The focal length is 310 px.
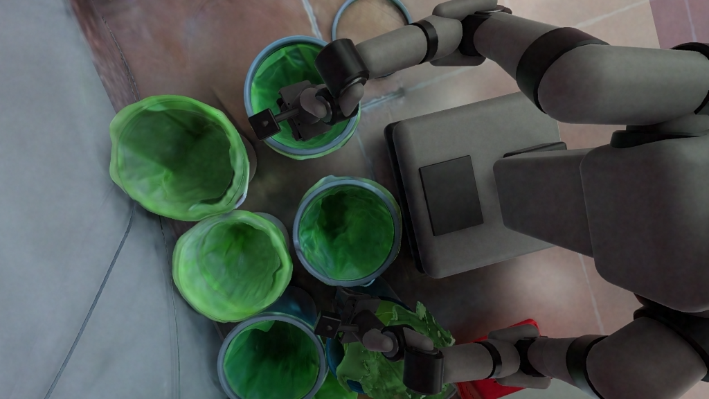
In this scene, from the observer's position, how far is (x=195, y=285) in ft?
2.501

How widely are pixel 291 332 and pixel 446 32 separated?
940mm

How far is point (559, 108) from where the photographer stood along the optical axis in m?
0.338

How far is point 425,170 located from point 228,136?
19.77 inches

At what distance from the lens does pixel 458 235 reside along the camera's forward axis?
0.875 metres

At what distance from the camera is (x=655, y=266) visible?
35.1cm

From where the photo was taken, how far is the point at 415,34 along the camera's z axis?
47.3 cm

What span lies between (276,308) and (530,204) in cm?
65.4

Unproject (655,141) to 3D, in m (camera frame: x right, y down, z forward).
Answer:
(0.335, -0.064, 0.342)

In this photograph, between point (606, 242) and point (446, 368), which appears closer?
point (606, 242)

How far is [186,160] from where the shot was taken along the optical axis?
0.894 m

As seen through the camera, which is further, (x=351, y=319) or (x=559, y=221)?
(x=351, y=319)

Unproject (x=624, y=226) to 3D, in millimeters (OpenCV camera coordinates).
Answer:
(331, 34, 377)

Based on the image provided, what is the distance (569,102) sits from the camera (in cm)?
32.6

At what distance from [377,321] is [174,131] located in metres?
0.675

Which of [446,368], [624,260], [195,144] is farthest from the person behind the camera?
[195,144]

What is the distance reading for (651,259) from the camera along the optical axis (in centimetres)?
35.4
